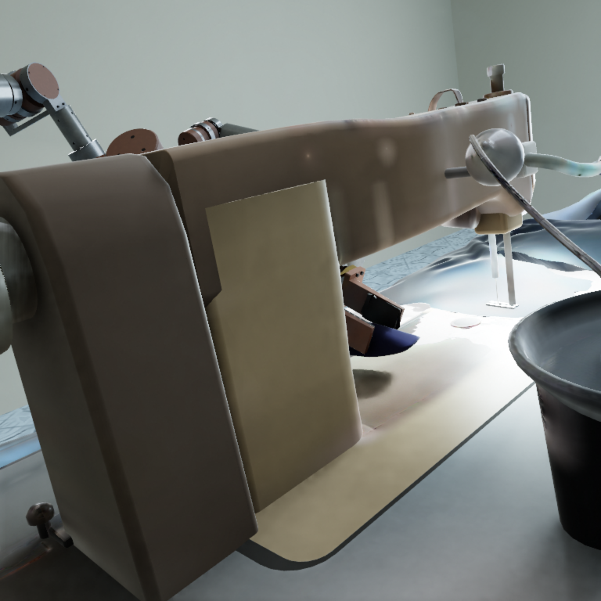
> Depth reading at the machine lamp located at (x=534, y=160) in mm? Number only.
524
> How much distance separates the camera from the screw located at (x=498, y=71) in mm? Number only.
545
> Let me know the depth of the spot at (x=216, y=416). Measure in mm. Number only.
312
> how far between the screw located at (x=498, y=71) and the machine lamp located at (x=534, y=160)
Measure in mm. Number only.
93
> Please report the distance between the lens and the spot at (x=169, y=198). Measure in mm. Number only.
295
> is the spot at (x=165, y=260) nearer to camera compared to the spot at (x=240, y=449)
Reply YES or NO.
YES
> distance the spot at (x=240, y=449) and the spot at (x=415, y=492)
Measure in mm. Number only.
104
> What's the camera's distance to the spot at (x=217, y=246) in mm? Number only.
319
